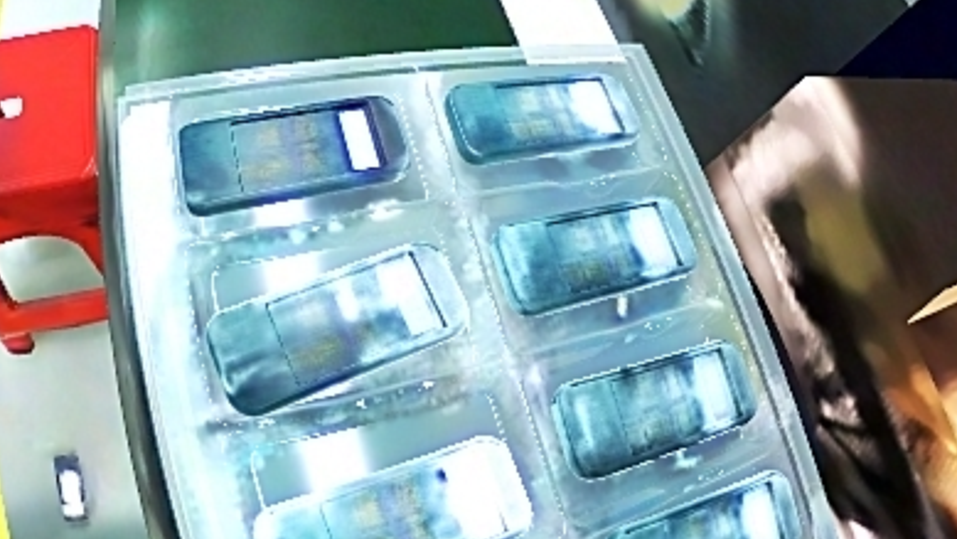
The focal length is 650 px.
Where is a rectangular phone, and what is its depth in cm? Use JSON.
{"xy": [293, 326], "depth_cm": 29.6}
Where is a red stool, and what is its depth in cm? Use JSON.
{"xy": [52, 168], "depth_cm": 71.9}
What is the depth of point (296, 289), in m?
0.301
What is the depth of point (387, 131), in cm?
35.2
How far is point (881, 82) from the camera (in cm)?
51.3
